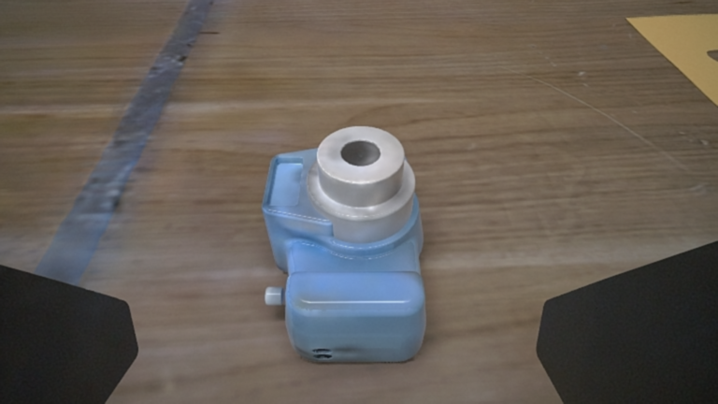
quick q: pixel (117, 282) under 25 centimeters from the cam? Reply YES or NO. YES
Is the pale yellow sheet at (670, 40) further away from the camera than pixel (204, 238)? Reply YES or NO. YES
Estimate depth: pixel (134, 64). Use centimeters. 26.8 centimeters from the camera.
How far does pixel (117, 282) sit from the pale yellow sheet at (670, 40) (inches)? They're about 13.6 inches apart.
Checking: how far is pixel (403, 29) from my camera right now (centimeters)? Estimated at 29.8 centimeters.
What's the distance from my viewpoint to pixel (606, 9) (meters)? Maybe 0.317 meters.
